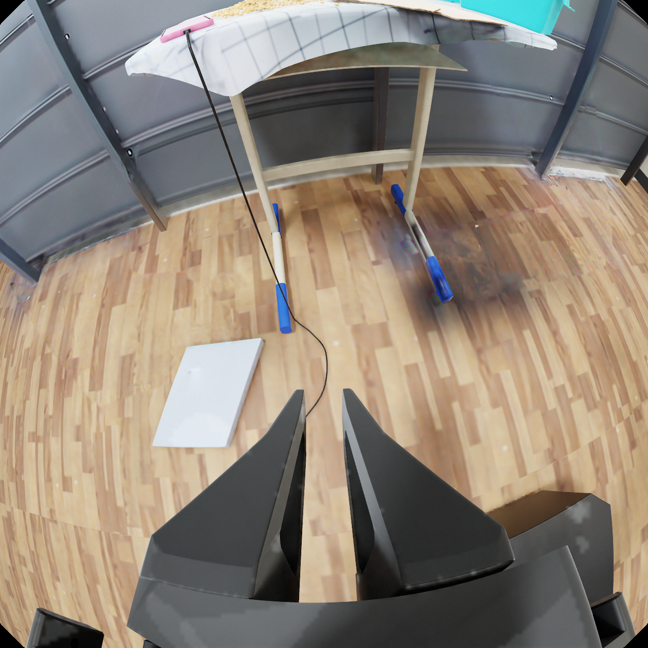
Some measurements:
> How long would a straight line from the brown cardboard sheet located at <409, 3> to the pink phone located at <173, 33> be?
My estimate is 320 mm.
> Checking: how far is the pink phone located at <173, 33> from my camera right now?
The pink phone located at <173, 33> sits about 226 mm away.
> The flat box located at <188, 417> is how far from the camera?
Roughly 763 mm from the viewpoint.
